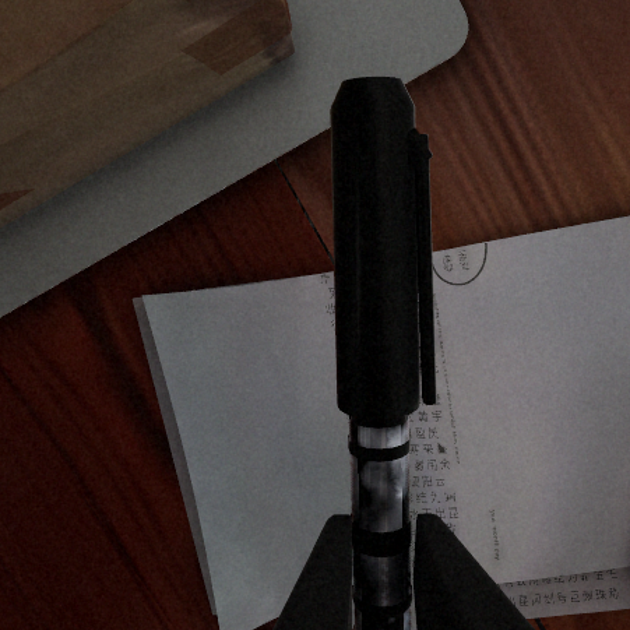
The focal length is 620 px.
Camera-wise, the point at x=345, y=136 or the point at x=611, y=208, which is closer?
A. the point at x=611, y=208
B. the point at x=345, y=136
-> B
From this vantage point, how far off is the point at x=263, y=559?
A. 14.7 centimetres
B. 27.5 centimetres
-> B
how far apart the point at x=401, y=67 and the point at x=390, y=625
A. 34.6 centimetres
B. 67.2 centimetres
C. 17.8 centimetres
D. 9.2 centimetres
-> C
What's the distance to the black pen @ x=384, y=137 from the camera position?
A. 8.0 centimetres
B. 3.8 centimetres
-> A
